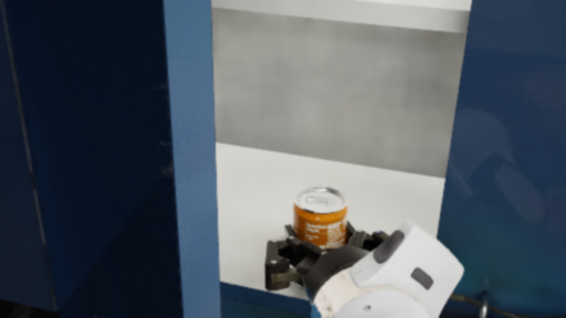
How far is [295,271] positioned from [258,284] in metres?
0.135

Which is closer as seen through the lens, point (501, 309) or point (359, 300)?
point (359, 300)

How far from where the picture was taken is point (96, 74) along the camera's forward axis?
1.281ft

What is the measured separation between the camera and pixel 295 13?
0.584m

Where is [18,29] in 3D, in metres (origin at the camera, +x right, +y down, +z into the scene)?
(-0.239, -0.117, 0.601)

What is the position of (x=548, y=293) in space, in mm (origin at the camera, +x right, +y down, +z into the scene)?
(239, 121, 598)

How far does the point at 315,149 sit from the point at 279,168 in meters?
0.068

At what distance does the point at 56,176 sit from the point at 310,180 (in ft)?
1.447

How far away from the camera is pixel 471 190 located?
57.8 centimetres

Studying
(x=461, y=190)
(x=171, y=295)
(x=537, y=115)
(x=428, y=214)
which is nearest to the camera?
(x=171, y=295)

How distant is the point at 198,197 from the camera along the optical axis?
0.320 metres

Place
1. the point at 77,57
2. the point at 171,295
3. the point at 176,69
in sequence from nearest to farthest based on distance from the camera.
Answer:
the point at 176,69 < the point at 171,295 < the point at 77,57

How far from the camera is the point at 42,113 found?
23.08 inches

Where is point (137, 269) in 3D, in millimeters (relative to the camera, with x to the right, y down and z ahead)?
(-89, 68, 409)

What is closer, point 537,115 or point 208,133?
point 208,133

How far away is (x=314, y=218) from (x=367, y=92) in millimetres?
334

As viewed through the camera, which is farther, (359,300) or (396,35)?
(396,35)

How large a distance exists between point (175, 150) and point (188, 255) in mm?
59

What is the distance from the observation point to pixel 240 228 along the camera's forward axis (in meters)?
0.848

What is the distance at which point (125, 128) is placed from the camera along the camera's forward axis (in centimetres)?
36.2

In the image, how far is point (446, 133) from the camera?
3.099 ft

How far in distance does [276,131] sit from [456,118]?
0.497 meters

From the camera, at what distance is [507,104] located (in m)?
0.536
